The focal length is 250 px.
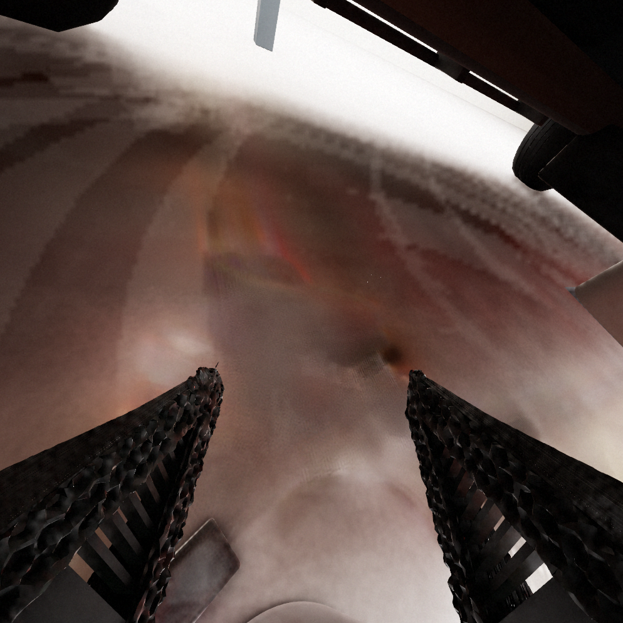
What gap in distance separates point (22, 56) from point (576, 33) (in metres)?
1.250

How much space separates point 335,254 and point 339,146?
0.781 m

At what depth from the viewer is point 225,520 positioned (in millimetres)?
299

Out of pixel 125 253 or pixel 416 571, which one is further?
pixel 125 253

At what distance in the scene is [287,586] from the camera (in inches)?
11.19

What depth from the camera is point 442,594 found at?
326 mm

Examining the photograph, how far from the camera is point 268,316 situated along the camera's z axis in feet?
1.596

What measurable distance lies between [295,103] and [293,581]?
1728 mm

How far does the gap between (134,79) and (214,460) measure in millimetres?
1215

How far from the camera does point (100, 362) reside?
35.1cm

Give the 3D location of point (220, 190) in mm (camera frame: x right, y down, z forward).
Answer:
(-237, -320, 666)

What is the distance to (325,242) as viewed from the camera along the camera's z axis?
2.259 ft

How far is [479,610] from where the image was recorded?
57mm

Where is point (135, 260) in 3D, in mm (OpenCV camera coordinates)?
(-319, -94, 461)

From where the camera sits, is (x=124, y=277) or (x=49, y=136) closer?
(x=124, y=277)

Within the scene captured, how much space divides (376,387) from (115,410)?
406mm

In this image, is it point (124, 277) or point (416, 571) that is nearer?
point (416, 571)

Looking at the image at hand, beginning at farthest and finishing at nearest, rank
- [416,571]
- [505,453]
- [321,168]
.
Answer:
1. [321,168]
2. [416,571]
3. [505,453]

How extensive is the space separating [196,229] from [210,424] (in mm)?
556

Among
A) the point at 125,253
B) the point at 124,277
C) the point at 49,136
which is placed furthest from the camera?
the point at 49,136

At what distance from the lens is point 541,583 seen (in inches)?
14.67

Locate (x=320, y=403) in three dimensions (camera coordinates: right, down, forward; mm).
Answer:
(16, 153, 421)

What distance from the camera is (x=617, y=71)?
0.666ft
